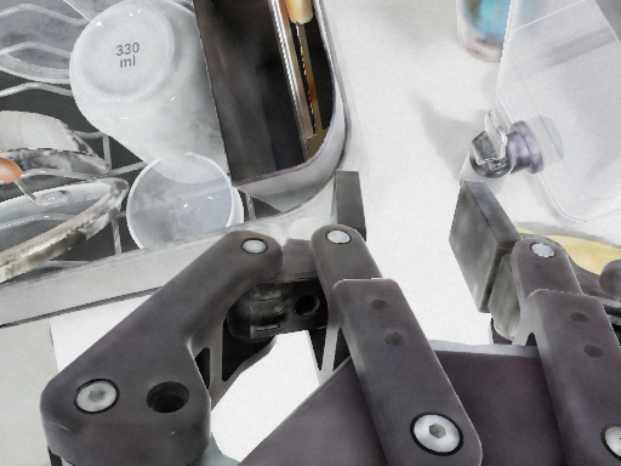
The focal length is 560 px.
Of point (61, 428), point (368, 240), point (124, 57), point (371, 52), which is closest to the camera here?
point (61, 428)

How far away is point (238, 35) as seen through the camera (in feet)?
1.045

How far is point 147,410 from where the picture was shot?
0.077 metres

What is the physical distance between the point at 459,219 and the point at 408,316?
79 mm

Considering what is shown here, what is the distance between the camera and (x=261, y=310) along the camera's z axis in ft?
0.389

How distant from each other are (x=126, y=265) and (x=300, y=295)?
0.195 m

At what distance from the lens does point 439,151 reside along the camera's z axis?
15.40 inches

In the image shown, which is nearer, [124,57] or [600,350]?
[600,350]

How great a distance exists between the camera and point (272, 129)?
0.340 m

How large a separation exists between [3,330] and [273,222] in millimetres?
584

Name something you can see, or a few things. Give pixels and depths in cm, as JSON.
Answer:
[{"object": "orange handled utensil", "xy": [303, 7], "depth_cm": 26.9}, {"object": "slender silver rod", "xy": [306, 132], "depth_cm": 30.1}, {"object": "glass pot lid", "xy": [23, 248], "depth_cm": 26.7}]

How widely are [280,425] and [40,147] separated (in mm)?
266

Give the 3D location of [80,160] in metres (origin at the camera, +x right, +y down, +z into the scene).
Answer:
(-0.156, -0.049, 0.380)

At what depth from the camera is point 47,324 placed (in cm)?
69.1

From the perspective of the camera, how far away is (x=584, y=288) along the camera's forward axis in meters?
0.123

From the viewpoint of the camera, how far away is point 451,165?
387 millimetres

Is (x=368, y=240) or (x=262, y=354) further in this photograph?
(x=368, y=240)

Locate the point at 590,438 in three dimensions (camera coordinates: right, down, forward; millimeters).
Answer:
(37, 27, 74)
